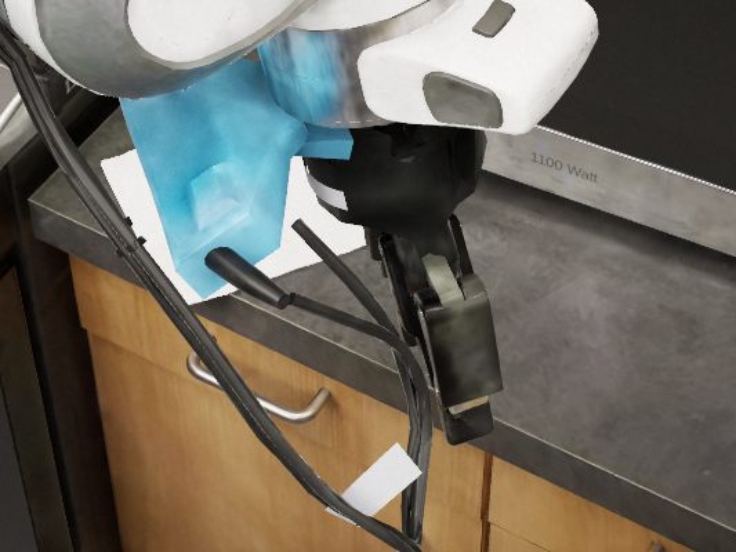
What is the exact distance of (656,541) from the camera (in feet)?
4.399

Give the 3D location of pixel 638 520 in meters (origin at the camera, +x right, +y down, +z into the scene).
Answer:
(0.167, 0.151, 1.283)

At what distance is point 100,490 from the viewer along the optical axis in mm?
1727

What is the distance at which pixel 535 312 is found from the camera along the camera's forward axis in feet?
4.426

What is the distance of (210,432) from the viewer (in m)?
1.562

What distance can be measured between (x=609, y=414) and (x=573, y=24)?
1.790 feet

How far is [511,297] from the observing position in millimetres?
1358

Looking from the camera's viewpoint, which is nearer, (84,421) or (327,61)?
(327,61)

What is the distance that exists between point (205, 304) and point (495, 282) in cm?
19.3

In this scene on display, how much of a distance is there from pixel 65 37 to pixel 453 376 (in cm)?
23.3

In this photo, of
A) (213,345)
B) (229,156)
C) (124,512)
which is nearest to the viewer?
(213,345)

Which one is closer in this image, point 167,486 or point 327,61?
point 327,61

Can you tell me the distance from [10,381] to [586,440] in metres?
0.461

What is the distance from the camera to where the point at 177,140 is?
2.679 feet

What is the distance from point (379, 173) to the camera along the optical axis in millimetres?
821

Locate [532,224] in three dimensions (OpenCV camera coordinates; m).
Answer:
(0.110, -0.035, 1.401)

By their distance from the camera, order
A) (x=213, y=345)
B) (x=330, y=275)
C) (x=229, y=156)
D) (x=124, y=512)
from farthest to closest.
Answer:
(x=124, y=512) → (x=330, y=275) → (x=229, y=156) → (x=213, y=345)

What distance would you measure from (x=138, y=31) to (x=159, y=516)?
3.422 feet

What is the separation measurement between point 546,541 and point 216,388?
0.876 feet

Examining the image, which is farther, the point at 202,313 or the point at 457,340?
the point at 202,313

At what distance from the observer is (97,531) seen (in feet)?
5.756

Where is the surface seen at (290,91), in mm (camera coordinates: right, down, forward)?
(-30, -71, 800)

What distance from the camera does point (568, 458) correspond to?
128.0 centimetres
